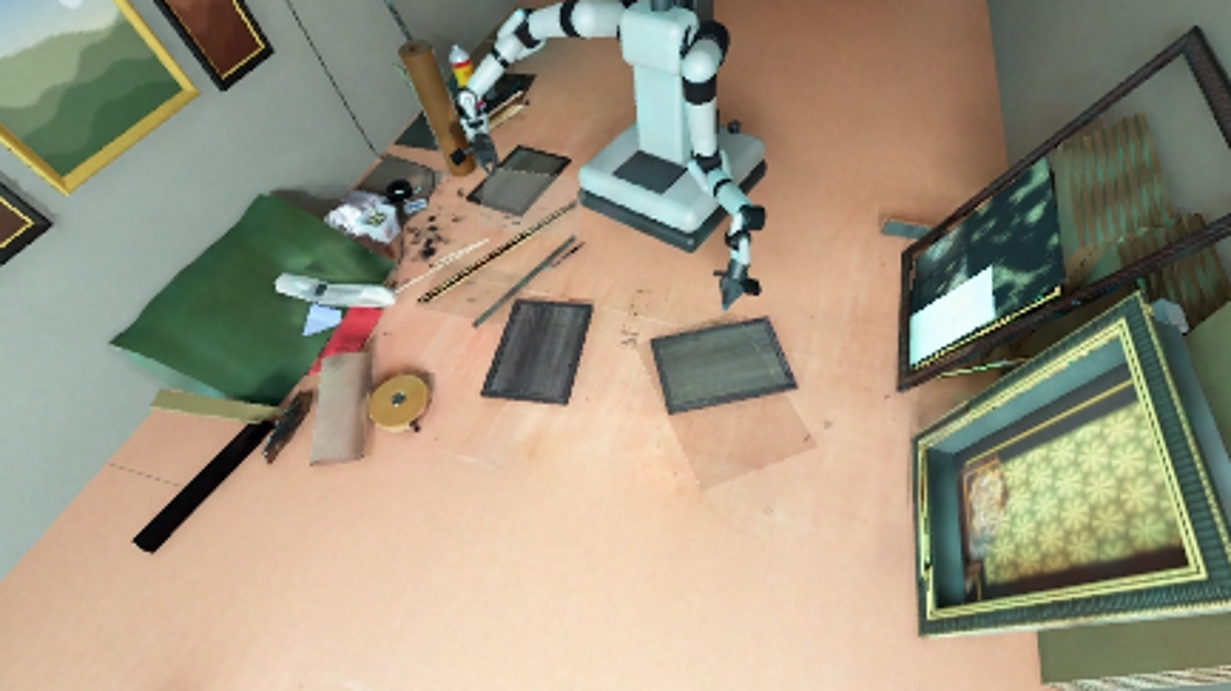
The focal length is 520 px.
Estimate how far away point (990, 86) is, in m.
2.115
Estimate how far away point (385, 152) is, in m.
2.206
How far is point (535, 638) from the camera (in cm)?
112.7
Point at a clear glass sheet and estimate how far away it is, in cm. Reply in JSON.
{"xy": [751, 410], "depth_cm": 136.7}
